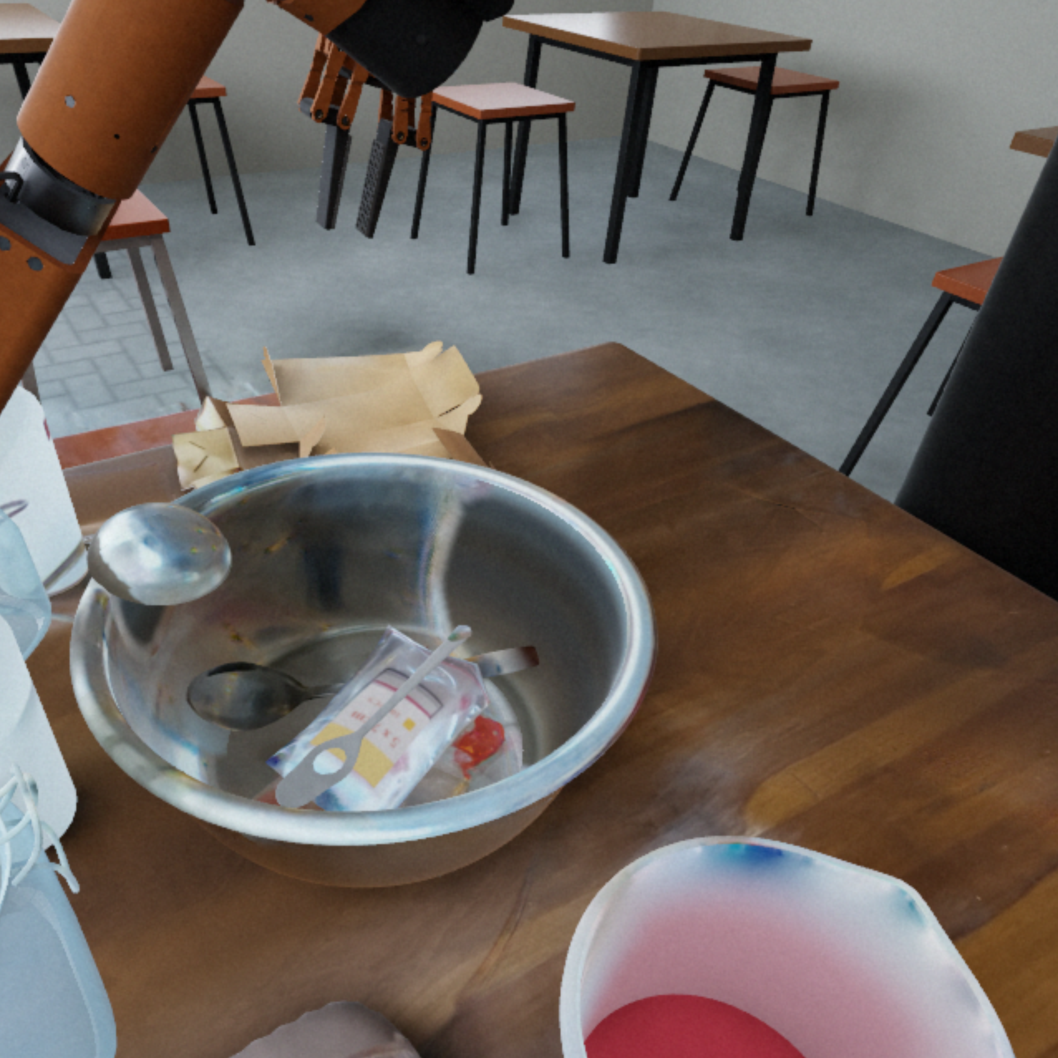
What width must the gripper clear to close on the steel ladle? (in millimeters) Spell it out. Sixty-four millimetres.
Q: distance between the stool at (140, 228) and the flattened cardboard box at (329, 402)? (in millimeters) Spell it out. One thousand one hundred sixty-one millimetres.
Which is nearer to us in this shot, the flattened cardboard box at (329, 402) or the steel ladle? The steel ladle.
